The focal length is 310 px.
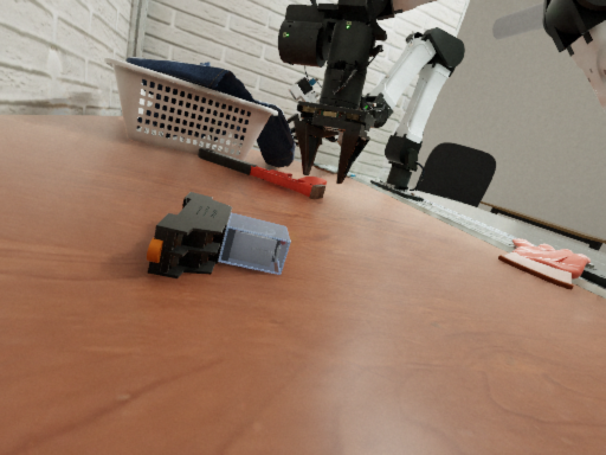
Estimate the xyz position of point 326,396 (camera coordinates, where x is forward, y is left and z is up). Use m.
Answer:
(0.099, -0.007, -0.054)

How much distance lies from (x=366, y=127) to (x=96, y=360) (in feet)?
1.346

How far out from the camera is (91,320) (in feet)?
0.336

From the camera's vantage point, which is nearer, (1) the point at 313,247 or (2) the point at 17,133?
(1) the point at 313,247

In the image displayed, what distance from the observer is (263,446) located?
0.255 feet

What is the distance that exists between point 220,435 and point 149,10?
3.721 ft

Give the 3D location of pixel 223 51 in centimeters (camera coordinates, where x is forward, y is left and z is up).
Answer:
(96.5, 24.7, 54.4)

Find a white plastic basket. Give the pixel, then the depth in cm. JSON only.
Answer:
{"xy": [134, 75], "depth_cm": 44.2}

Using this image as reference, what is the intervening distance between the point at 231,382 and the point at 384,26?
125.0cm

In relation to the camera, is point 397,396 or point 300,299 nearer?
point 397,396

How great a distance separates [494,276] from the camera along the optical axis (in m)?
0.304

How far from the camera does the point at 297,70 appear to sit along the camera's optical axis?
3.394 ft

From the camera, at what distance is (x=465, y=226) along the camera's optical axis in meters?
0.595

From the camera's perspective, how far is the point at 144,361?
0.303 ft

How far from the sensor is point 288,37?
429mm

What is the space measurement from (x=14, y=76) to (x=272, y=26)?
0.748 metres

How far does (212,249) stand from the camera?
0.152 meters

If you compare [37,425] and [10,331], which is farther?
[10,331]
